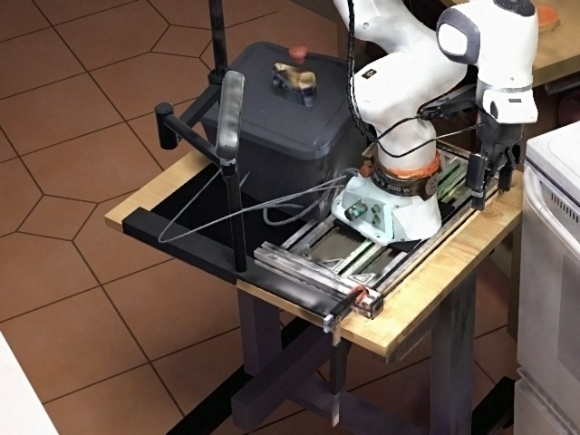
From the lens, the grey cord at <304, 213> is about 2.85 metres away.
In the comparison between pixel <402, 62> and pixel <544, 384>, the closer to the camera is pixel <402, 62>.
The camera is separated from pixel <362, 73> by 2.60 metres.
